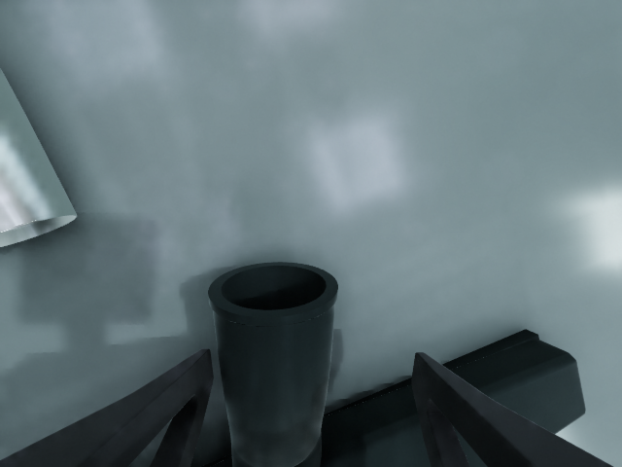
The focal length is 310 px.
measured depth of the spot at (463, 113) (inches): 6.0
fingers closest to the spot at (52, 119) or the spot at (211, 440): spot at (211, 440)
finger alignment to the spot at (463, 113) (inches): right: 2.9 and up: 3.3
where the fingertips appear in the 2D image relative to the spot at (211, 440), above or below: above
